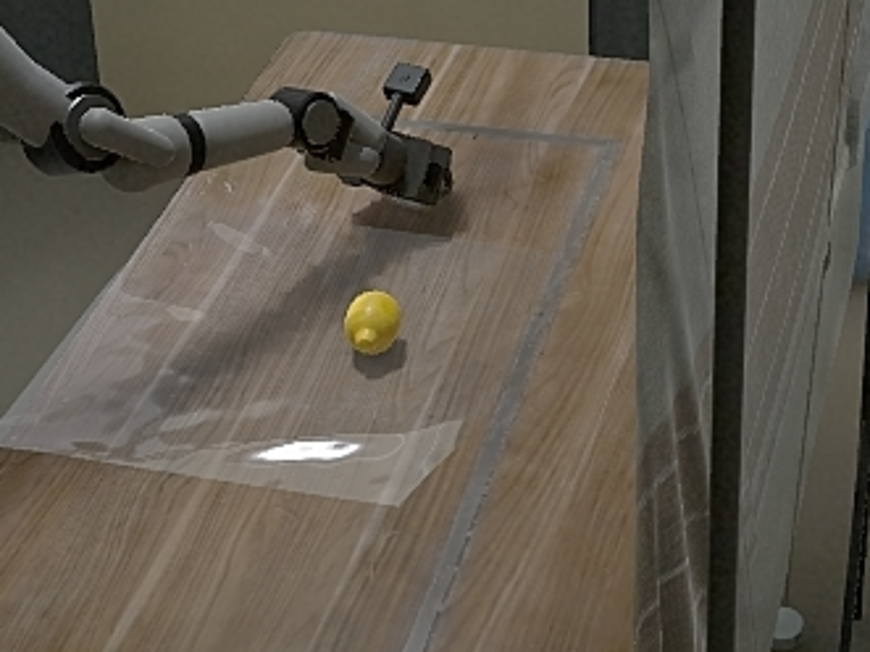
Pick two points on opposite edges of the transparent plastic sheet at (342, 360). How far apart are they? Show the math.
Real size ≈ 46.2 cm
Edge pixels: (76, 324), (501, 382)
Apparent size = √((501 - 76)² + (382 - 324)²) = 429 px
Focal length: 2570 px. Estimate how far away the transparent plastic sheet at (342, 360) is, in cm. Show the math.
Depth = focal length × real size / apparent size = 2570 × 46.2 / 429 = 276.8 cm
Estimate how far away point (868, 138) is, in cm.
414.3
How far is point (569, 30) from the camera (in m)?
4.474
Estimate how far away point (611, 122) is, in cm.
306.6
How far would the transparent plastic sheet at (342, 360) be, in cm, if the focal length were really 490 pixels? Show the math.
Depth = focal length × real size / apparent size = 490 × 46.2 / 429 = 52.8 cm
